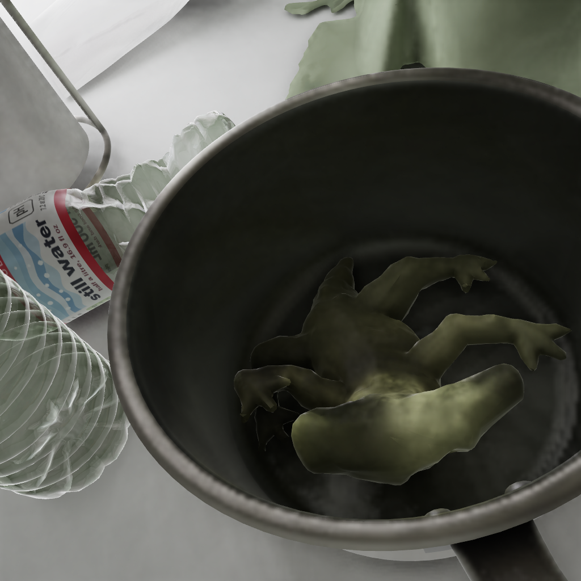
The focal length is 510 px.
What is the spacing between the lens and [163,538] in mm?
193

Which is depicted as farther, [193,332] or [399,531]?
[193,332]

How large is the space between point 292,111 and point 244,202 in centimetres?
3.8

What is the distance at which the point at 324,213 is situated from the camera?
0.224 meters

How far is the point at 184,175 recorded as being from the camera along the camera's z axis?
0.583 ft

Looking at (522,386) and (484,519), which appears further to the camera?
(522,386)

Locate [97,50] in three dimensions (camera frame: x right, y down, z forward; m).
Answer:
(-0.168, -0.209, 0.446)

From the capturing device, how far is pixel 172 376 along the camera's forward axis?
16.2cm

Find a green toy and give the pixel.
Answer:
(348, 340)

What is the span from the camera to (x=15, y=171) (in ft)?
0.942

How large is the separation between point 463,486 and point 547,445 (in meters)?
0.031

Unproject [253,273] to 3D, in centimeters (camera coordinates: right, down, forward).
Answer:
(-1.6, -0.7, 22.1)

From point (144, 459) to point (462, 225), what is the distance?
0.167 metres

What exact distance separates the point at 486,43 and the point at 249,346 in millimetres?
198

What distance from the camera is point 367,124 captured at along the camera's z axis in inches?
7.59

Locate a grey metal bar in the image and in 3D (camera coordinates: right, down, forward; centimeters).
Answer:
[20,22], at (-15.2, -15.1, 28.8)

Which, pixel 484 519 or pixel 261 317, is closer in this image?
pixel 484 519

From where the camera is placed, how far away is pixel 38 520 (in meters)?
0.211

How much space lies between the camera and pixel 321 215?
0.737 ft
